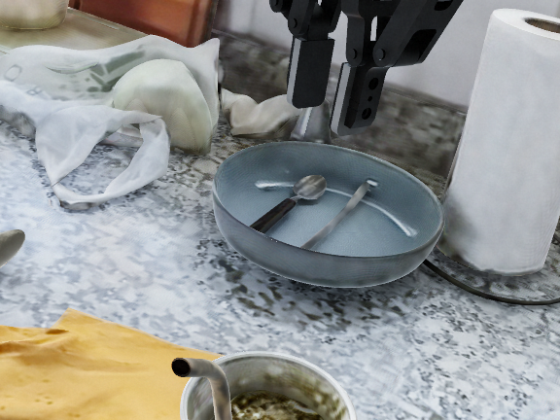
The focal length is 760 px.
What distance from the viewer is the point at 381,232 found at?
62.9cm

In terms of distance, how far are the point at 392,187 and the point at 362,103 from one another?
0.30 m

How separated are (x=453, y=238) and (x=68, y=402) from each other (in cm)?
33.8

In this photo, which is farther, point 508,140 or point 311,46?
point 508,140

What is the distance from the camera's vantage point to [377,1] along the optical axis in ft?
1.16

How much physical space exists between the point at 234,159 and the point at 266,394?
0.30 metres

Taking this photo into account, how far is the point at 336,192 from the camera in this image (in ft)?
2.22

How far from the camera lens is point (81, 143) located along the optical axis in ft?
2.16

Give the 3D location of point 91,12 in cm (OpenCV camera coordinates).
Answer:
(-22.0, -23.1, 90.3)

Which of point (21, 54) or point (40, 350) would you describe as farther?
point (21, 54)

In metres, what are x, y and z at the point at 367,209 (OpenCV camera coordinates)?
(0.076, 0.000, 0.661)

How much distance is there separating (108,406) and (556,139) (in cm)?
36.3

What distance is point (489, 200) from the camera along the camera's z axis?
0.58 meters

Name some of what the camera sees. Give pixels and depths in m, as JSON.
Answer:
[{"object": "black handled spoon", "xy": [266, 222], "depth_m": 0.596}, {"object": "paper towel roll", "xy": [519, 134], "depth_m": 0.555}, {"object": "metal bombilla", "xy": [225, 409], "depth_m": 0.276}, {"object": "white plastic bag", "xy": [164, 116], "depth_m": 0.716}]

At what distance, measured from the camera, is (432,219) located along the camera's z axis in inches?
24.14

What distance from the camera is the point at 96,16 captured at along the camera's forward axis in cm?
90.1

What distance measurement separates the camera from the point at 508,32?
1.765ft

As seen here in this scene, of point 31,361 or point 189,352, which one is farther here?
point 189,352
